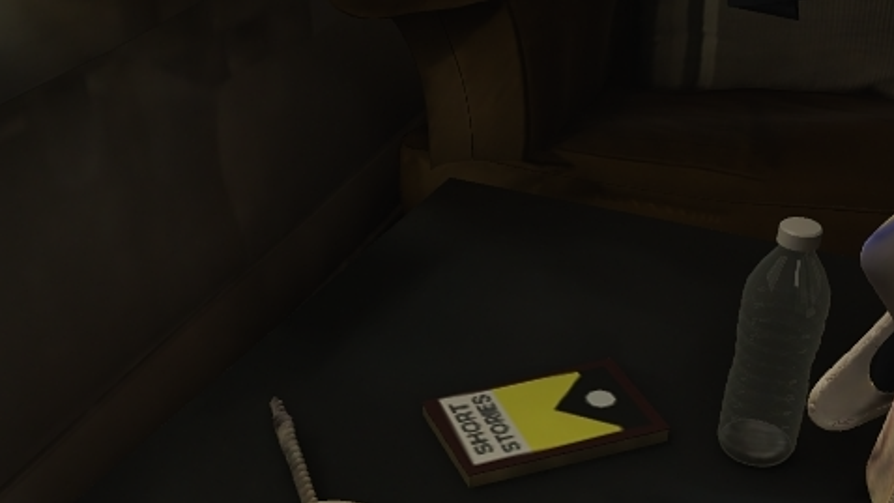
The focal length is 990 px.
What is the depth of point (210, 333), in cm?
154.4
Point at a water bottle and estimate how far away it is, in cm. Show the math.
Position in the image: (784, 281)
Opposite edges: (735, 348), (811, 363)
Size in pixels = sqrt((811 - 735)**2 + (363 - 348)**2) = 77 px
Actual size ~ 5.6 cm
Depth = focal length * actual size / size in pixels = 990 * 5.6 / 77 = 72.0 cm
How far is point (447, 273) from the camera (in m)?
1.029
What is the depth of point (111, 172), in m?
1.264
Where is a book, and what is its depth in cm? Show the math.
Position in the image: (588, 410)
Opposite edges: (443, 445), (645, 397)
Size in pixels = sqrt((645 - 443)**2 + (445 - 397)**2) = 208 px
Actual size ~ 17.9 cm
Depth = focal length * actual size / size in pixels = 990 * 17.9 / 208 = 85.2 cm
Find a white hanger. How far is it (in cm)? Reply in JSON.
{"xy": [844, 386], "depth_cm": 59.5}
